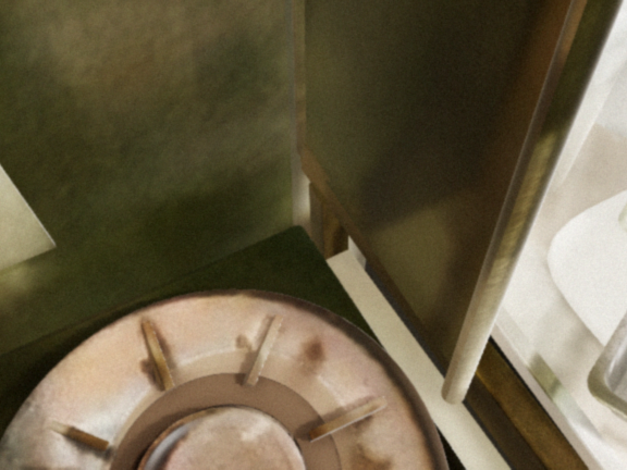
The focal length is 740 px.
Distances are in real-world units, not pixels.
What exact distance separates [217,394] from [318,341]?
0.073 m

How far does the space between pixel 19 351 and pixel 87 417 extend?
76 millimetres

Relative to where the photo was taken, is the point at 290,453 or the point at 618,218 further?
the point at 618,218

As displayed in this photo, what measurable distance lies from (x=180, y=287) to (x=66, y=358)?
9.0 centimetres

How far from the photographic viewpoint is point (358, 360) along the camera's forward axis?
0.473 meters

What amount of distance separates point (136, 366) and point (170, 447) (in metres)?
0.062

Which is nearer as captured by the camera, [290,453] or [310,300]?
[290,453]

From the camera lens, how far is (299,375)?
0.470 meters

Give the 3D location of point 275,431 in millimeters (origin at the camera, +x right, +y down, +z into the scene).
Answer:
(-22, 117, 440)

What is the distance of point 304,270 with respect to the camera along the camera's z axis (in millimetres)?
523

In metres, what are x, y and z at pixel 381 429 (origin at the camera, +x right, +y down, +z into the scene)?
(0.041, 0.117, 0.447)

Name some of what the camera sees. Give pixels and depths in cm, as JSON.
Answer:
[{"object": "burner ring", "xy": [250, 331], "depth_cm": 48.6}]

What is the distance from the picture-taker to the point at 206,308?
1.619ft

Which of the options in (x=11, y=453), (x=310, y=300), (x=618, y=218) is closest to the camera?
(x=11, y=453)

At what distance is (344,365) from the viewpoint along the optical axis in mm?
472

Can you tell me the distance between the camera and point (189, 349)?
479 mm

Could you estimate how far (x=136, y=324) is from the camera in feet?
1.585

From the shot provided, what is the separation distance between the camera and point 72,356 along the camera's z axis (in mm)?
467
